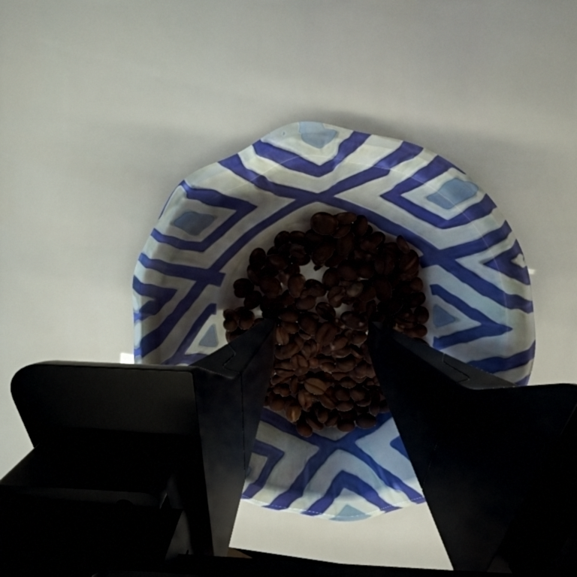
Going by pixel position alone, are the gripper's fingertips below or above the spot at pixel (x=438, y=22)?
below

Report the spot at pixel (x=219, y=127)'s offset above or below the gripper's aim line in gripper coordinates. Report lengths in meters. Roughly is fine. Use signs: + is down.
-0.09

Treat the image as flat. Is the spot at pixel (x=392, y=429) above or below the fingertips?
below

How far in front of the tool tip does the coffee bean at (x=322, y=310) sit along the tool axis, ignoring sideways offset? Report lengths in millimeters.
10

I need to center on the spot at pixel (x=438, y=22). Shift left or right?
right

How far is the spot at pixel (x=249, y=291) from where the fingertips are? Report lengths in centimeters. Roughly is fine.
4

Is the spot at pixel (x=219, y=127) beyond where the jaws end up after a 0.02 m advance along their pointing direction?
yes

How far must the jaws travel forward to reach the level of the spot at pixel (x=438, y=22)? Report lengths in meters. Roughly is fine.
0.04

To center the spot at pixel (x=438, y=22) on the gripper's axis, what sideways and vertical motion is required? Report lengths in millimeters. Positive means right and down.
(47, -126)

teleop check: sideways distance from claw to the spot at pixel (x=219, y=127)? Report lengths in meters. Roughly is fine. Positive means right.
-0.05

